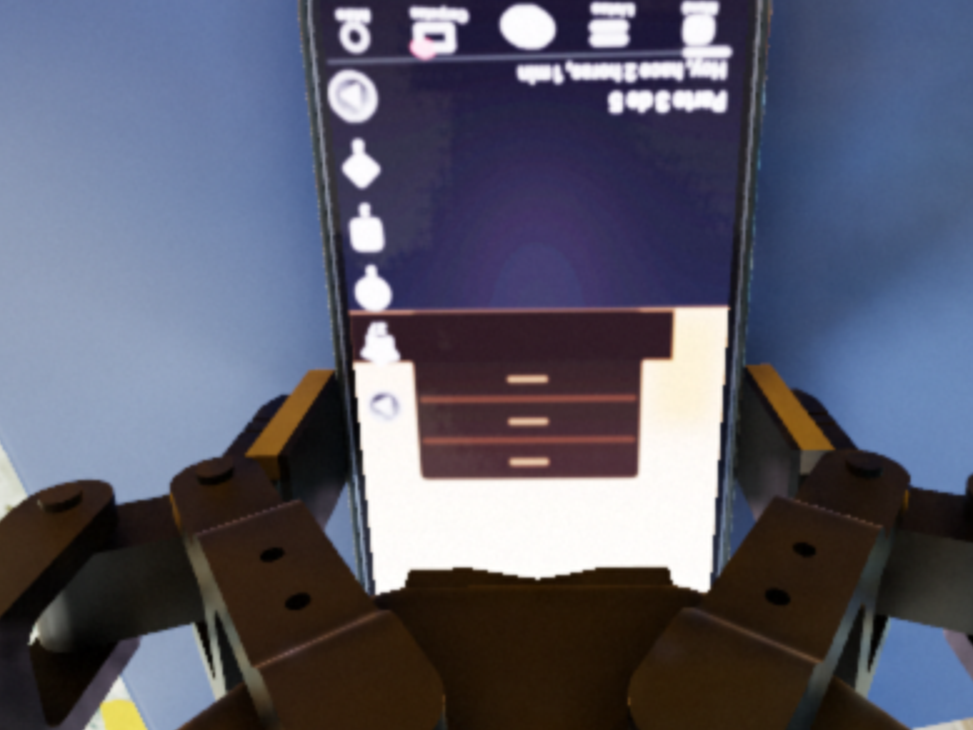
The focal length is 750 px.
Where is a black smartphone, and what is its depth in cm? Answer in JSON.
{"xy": [458, 166], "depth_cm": 12.7}
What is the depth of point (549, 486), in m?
0.145
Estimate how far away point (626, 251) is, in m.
0.131
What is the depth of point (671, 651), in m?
0.063
